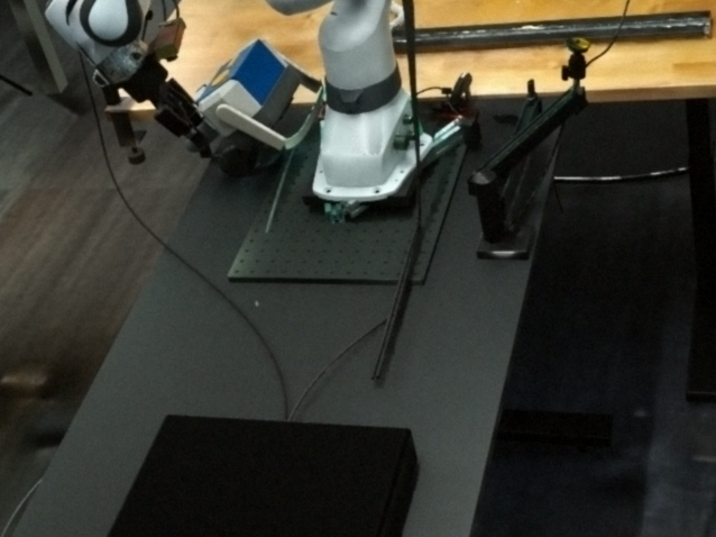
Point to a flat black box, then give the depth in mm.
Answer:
(190, 530), 1594 mm

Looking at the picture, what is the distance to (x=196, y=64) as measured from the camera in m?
2.68

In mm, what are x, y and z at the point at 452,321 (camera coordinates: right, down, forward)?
(129, 73, 1897)

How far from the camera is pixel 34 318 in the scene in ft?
11.07

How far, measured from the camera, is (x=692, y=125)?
8.594 ft

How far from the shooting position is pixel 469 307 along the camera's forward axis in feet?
6.28

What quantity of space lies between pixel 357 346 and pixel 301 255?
0.754 ft

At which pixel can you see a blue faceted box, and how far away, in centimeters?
(262,88), 212.7 centimeters

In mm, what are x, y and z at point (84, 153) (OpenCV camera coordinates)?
(-809, -341, 3983)

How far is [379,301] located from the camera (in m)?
1.96

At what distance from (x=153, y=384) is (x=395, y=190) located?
0.48 metres

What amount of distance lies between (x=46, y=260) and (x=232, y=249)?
62.08 inches

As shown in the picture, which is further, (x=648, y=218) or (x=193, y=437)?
(x=648, y=218)

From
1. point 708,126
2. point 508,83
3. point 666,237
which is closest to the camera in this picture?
point 508,83

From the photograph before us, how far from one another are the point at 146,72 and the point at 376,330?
2.133 ft

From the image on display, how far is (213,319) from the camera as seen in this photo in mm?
1997

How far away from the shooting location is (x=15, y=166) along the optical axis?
4004 mm

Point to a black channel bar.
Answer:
[467, 39]

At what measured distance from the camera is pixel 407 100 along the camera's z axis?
6.978ft

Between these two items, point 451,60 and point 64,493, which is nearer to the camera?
point 64,493
